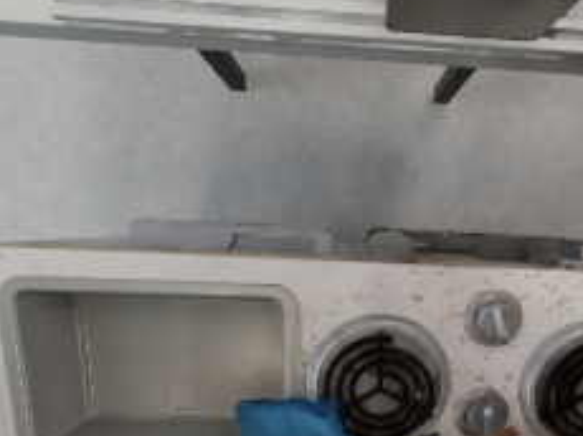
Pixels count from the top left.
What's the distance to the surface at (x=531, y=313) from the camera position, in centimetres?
Close to 29.8 cm.
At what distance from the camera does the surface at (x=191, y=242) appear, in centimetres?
It's about 48.7 cm away.
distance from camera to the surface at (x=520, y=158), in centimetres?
The camera is 86.2 cm from the surface at (x=520, y=158).
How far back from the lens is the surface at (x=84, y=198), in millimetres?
1029 mm from the camera.
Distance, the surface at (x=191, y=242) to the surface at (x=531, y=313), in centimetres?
roughly 38.3 cm
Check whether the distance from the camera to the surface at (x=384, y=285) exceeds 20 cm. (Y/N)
Y
